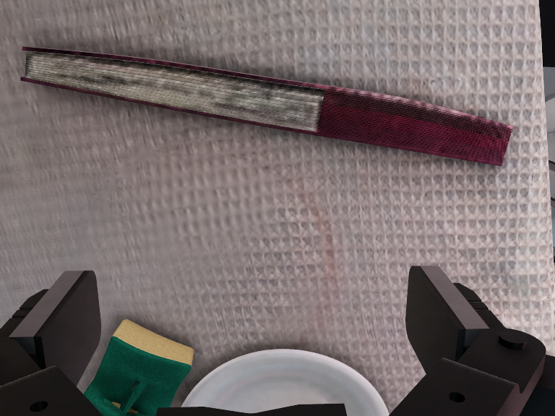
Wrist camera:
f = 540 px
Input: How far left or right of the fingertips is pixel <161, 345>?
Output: Looks like 2.8 inches to the left.
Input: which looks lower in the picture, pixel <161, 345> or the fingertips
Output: Pixel <161, 345> is lower in the picture.
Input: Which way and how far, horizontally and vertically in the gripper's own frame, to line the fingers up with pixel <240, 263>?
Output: To line the gripper up with pixel <240, 263> in its own frame, it should move 0.5 inches to the left and 3.5 inches down.
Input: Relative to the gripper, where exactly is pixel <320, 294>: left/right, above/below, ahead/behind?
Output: To get to pixel <320, 294>: 1.9 inches to the right, 4.5 inches down and 9.1 inches forward.
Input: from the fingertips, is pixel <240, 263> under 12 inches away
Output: Yes.
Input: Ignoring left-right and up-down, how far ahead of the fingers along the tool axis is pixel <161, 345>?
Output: 8.4 inches ahead.
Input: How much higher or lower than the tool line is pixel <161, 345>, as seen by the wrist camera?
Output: Pixel <161, 345> is 5.7 inches down.
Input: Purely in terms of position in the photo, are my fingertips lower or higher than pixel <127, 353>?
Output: The fingertips are higher in the photo.
